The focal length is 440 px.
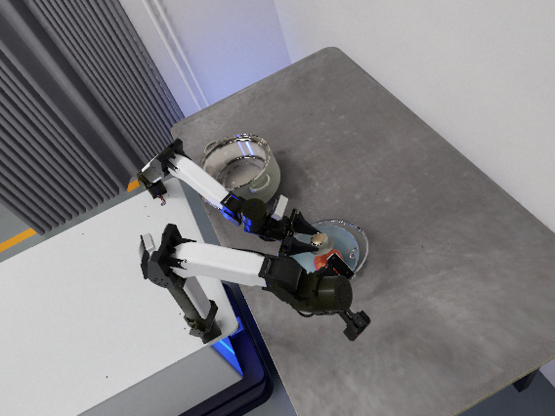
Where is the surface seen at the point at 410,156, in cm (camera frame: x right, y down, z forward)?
(41.5, -16.0, 136.4)

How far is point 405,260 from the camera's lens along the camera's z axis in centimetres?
116.2

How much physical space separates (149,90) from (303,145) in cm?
122.3

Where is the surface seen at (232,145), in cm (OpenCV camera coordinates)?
(-15.1, -20.9, 144.7)

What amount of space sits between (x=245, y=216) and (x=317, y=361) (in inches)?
15.44

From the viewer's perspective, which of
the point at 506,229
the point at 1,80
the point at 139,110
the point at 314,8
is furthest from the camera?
the point at 139,110

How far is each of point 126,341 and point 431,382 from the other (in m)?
0.799

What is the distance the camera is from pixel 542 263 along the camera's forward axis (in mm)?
1062

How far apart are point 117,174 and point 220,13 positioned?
3.698 feet

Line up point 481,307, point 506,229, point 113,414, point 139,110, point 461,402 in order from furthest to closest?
point 139,110, point 113,414, point 506,229, point 481,307, point 461,402

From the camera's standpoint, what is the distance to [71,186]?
2561 millimetres

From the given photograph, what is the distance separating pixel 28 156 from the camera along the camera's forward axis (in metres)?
2.320

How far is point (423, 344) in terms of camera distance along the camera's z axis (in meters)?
1.024

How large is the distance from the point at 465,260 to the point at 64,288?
1.192 meters

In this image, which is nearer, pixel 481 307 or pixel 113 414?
pixel 481 307

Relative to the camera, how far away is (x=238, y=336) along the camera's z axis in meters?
1.813

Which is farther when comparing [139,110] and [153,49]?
[139,110]

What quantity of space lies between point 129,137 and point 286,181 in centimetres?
140.3

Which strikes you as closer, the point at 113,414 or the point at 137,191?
the point at 113,414

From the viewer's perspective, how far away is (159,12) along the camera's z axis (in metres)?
2.119

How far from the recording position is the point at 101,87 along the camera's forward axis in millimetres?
2235

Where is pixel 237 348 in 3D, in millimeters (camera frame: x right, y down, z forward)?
(-161, 568, 1784)

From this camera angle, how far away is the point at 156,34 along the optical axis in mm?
2185
